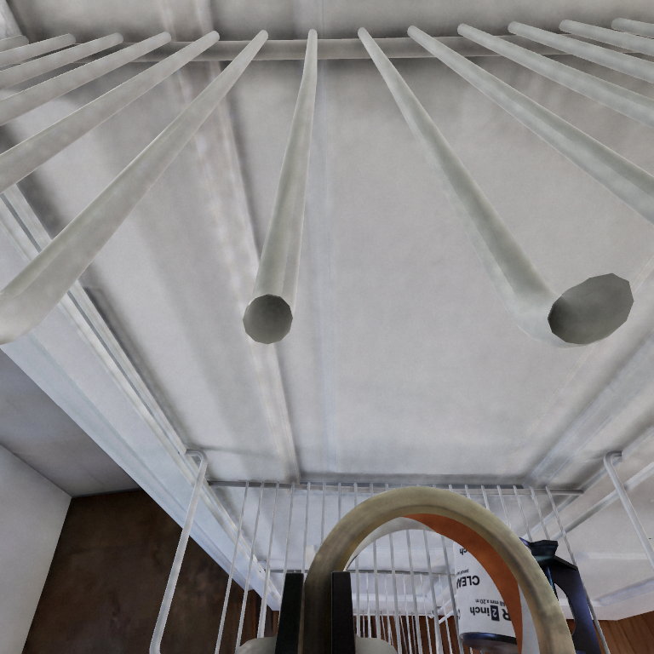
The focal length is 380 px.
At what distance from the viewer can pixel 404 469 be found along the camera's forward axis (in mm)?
307

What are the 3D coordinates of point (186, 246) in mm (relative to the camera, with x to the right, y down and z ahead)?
(-57, -33, 153)

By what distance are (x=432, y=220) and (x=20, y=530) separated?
3.826ft

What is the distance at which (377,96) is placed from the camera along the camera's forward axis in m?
0.116

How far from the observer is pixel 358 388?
0.745 feet

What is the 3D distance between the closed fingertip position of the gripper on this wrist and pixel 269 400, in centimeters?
11.7

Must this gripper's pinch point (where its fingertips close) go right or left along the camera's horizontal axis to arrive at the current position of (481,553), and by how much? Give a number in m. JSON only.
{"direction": "right", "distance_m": 0.071}

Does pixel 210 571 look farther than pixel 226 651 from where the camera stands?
Yes

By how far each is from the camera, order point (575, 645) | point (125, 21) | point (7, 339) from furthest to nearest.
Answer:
point (575, 645) → point (125, 21) → point (7, 339)

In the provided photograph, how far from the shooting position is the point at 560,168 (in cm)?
13.0

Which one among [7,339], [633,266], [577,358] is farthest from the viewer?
[577,358]

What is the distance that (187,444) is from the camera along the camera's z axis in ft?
0.915

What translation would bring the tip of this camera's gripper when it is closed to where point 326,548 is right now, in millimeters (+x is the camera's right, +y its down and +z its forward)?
(3, -11, 13)

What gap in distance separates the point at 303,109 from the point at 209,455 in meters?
0.290

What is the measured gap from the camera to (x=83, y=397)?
0.309 metres

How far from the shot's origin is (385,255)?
0.516ft

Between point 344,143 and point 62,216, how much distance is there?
111 millimetres

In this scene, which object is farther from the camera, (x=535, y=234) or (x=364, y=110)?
(x=535, y=234)

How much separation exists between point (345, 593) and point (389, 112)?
159 mm

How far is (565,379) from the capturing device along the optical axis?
0.218 meters

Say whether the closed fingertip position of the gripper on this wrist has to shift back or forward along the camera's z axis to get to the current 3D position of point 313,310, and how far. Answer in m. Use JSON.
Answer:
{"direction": "forward", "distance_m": 0.048}

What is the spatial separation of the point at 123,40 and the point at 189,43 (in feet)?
0.061

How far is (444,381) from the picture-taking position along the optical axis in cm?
21.9

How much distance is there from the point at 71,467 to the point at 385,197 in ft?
3.709

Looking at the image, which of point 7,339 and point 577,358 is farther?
point 577,358

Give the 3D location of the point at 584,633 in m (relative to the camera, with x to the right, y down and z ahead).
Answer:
(0.163, 0.194, 0.237)

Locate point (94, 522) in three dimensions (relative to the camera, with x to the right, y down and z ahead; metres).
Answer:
(-0.633, 0.533, 1.024)
